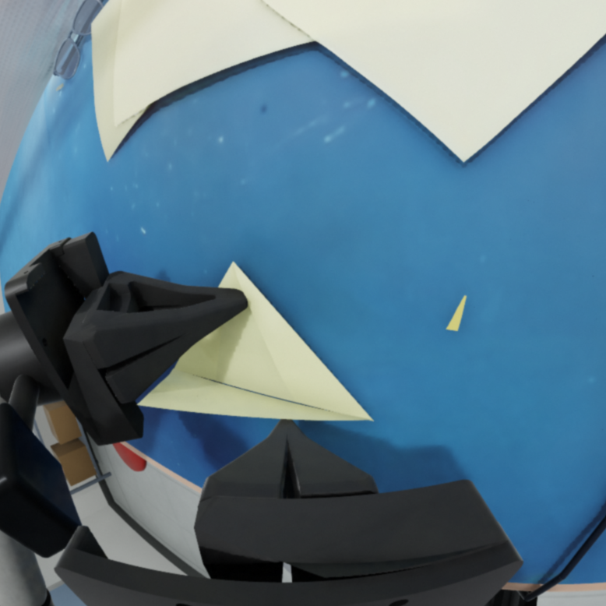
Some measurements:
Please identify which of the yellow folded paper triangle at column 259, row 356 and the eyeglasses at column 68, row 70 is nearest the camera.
Closer: the yellow folded paper triangle
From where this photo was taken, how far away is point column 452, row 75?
That's 3.6 in.
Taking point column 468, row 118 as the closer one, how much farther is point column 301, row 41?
Point column 301, row 41 is farther by 0.9 in.
